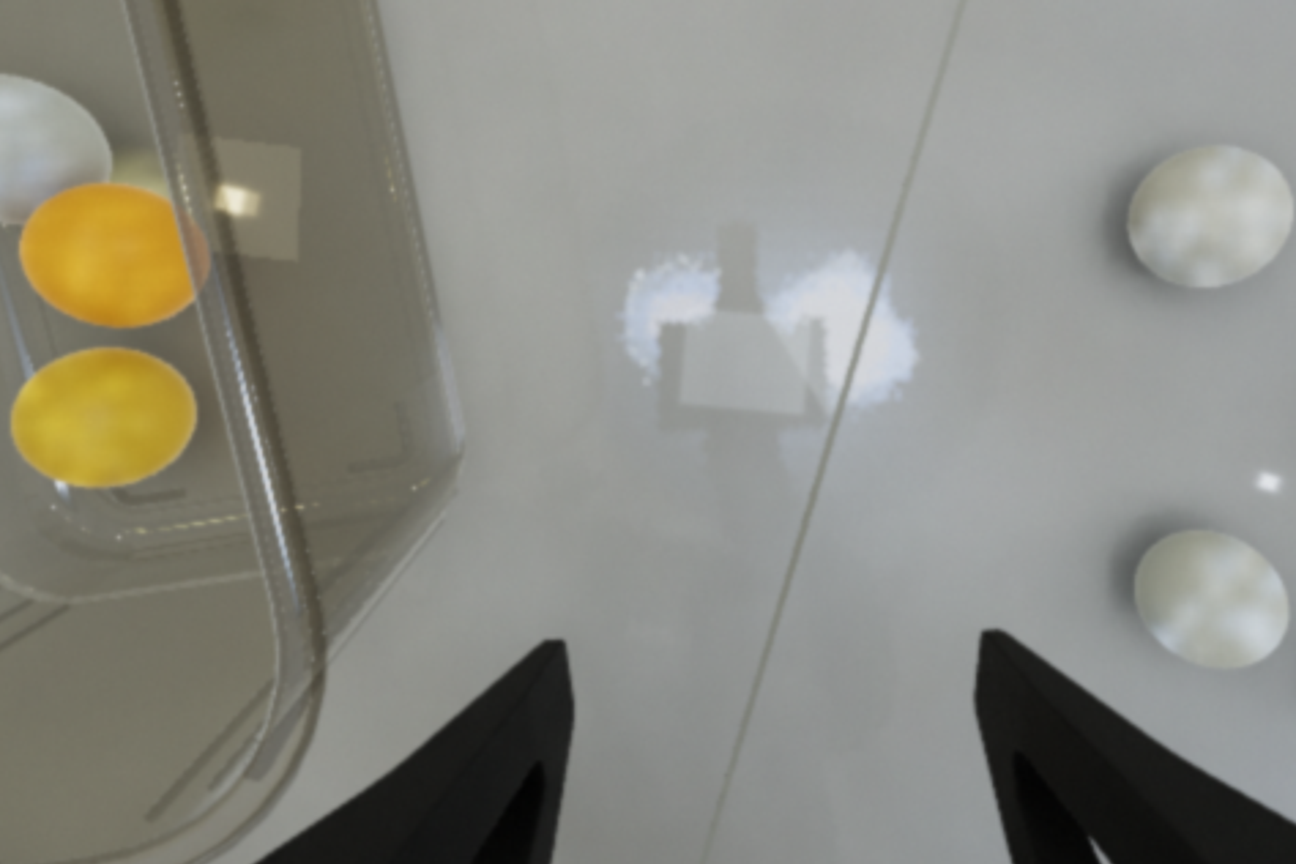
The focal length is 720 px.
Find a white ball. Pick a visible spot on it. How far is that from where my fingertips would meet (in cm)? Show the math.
Where the fingertips would meet: pixel (773, 672), depth ≈ 10.3 cm
White ball: pixel (1190, 578), depth ≈ 21.4 cm
Ahead = object depth - fingertip depth = 21.4 - 10.3 = 11.1 cm
Right of the fingertips ≈ 12.8 cm
Down from the fingertips ≈ 2.3 cm
Straight-line distance = √(ahead² + right² + down²) = √(11.1² + 12.8² + 2.3²) = 17.1 cm
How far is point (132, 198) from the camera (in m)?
0.197
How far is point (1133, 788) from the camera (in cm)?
6.2
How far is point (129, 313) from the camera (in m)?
0.198
